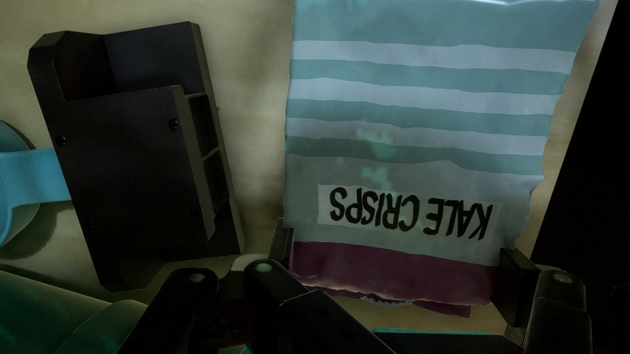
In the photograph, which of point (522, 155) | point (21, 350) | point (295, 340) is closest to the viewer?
point (295, 340)

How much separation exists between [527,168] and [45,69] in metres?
0.15

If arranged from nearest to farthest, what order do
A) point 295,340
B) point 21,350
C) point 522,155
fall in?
point 295,340 → point 522,155 → point 21,350

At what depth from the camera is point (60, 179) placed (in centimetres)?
15.3

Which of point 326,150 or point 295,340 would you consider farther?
point 326,150

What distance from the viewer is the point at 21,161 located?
0.501 ft

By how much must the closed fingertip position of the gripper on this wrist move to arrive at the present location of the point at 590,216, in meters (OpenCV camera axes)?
(0.457, 0.045, 0.514)

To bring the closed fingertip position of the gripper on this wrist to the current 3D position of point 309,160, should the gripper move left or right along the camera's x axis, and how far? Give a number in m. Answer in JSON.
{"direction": "left", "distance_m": 0.031}

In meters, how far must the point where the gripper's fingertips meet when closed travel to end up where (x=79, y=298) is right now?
0.14

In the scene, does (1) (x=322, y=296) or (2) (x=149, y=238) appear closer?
(1) (x=322, y=296)

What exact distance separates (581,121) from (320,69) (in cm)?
76.6

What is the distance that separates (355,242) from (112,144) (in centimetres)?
9.0

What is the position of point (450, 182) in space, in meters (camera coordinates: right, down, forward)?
(0.045, 0.002, 0.129)

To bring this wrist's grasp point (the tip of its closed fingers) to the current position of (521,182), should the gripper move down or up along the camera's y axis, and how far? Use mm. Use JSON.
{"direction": "up", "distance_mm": 22}

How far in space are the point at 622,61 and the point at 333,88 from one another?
719 mm

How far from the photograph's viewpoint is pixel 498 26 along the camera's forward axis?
0.343 feet

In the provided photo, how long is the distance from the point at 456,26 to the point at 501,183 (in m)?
0.05

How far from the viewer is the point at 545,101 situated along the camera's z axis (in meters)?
0.11

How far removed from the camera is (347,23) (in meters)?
0.11

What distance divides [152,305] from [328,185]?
0.221 ft

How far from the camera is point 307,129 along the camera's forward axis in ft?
0.42

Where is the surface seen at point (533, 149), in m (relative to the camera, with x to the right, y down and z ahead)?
(0.068, -0.009, 0.121)

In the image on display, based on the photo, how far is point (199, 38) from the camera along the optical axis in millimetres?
155

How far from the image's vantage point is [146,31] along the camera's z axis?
0.489 ft

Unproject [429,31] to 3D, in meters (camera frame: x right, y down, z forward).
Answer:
(0.032, -0.041, 0.110)

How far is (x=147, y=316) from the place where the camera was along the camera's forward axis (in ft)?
0.29

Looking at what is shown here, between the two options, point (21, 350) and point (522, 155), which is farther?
point (21, 350)
